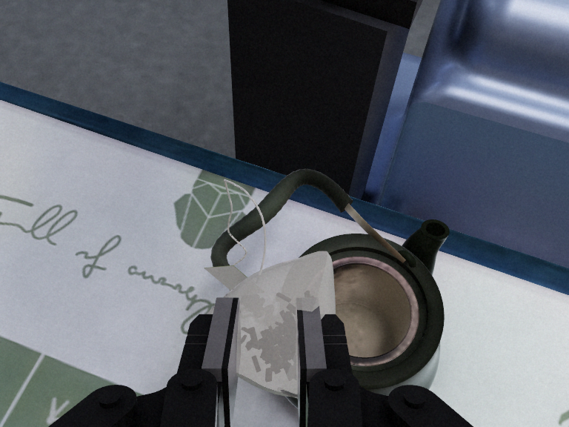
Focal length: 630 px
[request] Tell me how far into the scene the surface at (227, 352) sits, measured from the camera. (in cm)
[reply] 16.3
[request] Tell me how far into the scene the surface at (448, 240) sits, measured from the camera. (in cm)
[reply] 39.8
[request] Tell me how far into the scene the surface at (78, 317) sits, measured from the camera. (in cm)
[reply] 36.3
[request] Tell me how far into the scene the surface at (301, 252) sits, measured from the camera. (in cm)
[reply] 39.0
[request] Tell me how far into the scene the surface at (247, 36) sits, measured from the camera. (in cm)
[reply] 56.1
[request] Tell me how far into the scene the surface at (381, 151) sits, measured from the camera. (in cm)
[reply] 96.2
